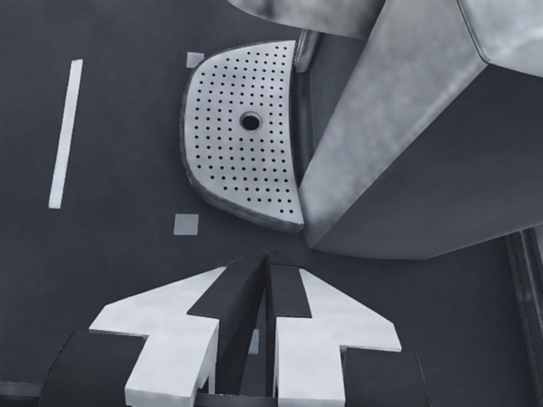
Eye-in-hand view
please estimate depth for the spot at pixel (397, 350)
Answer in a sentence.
The distance between the camera and the spot at pixel (397, 350) comes out to 8.3 cm.
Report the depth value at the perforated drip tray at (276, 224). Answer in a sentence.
As far as I can tell, the perforated drip tray at (276, 224) is 35.7 cm from the camera.
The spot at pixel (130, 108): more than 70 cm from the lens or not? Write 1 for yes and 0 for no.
0
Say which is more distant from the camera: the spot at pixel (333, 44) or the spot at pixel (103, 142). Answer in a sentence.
Of the spot at pixel (333, 44) and the spot at pixel (103, 142), the camera is farther from the spot at pixel (103, 142).
